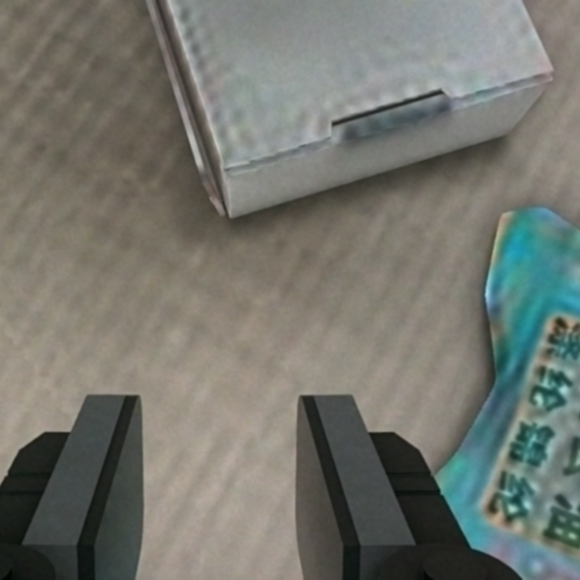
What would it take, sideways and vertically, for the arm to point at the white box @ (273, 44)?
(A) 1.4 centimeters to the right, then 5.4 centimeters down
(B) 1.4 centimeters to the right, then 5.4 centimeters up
(B)
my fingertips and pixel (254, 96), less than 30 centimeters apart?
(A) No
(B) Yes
(B)
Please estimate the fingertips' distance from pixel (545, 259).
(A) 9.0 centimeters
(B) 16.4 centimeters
(B)
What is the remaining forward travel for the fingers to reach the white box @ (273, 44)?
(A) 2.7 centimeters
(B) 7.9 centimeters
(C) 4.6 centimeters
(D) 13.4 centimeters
(D)
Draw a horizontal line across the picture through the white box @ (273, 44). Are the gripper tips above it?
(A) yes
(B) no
(B)
